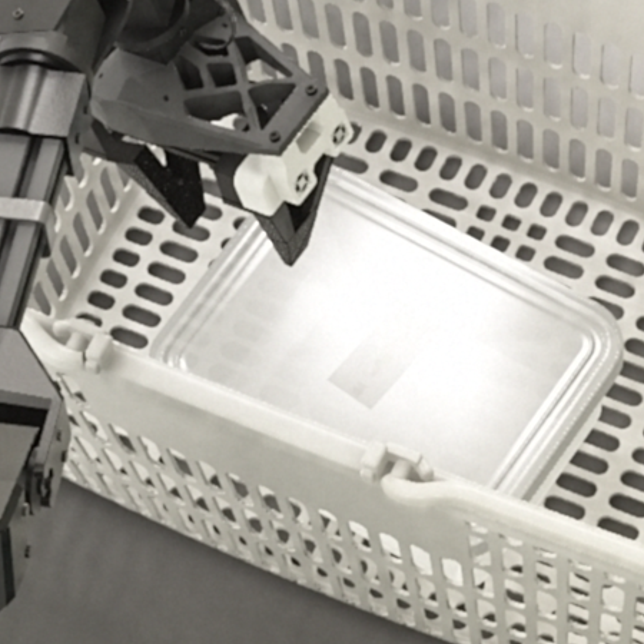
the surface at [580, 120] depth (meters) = 1.9
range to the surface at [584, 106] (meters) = 1.9
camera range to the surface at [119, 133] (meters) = 1.7
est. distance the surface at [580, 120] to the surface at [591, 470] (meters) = 0.2
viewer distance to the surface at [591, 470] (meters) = 1.8
